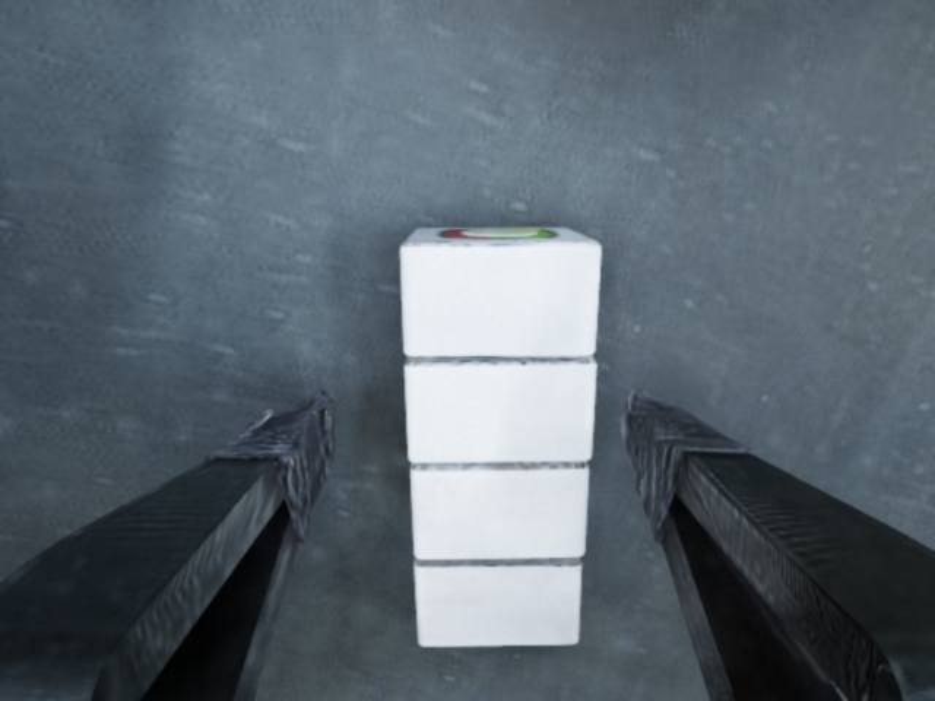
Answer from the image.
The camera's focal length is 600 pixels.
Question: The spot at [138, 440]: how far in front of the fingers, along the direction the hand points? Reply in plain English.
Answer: Moving straight along its axis, the tool tip reaches the level of the spot at [138, 440] after 12 mm.

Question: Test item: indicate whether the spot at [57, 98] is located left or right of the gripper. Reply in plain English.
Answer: In the photo, the spot at [57, 98] is found to the left of the gripper.

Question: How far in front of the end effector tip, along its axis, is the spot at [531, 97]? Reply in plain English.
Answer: The approach-axis offset between the TCP and the spot at [531, 97] is 41 mm.

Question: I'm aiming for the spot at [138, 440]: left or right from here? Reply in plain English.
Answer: Horizontally, the spot at [138, 440] is offset from the gripper to the left.

